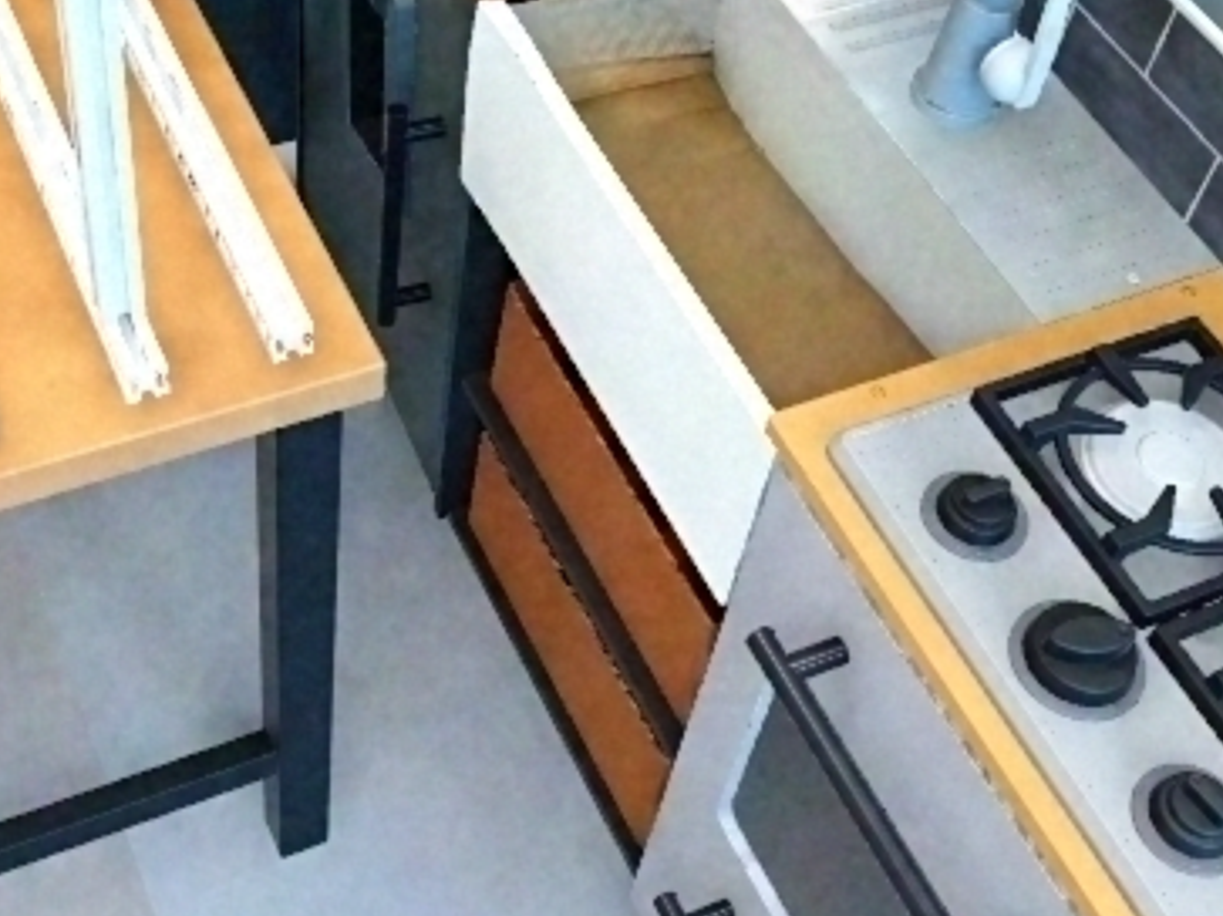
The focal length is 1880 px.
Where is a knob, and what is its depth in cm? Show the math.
Position in the image: (1089, 671)
Endpoints: (1024, 655), (1137, 655)
Span in the image = 1137 - 1024 = 113 px
Physical span ≈ 4.8 cm
Distance from the camera = focal length · physical span / span in the image = 1880 · 4.8 / 113 = 79.9 cm
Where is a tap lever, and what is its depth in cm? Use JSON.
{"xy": [1012, 72], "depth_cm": 97.1}
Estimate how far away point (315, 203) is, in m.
1.597
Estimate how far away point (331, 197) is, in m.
1.534
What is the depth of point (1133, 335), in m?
0.910
